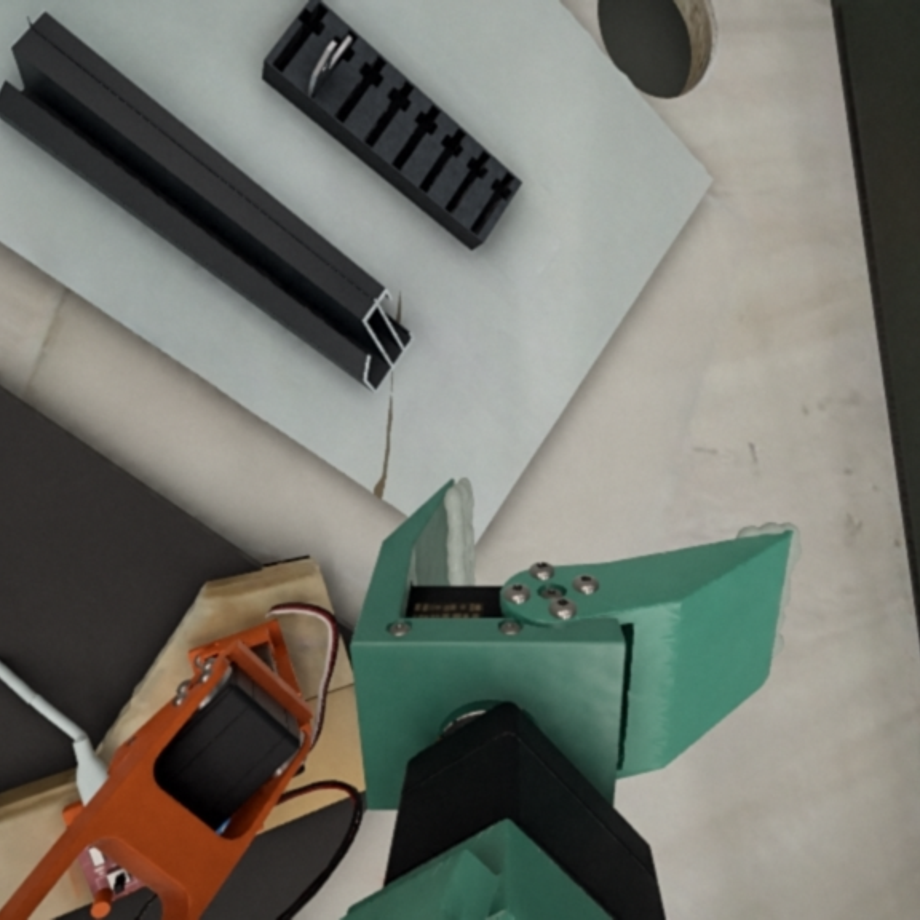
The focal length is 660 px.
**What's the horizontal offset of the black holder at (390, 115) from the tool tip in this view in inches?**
left by 2.4

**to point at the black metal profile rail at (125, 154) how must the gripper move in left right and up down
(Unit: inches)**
left by 6.2, then up by 4.3

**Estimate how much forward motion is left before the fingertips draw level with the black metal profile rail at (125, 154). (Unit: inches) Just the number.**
4.2

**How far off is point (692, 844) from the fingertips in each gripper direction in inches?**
right by 4.4, then down by 11.8, then forward by 5.4

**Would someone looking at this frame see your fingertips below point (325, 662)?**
no

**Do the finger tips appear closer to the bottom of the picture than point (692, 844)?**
no

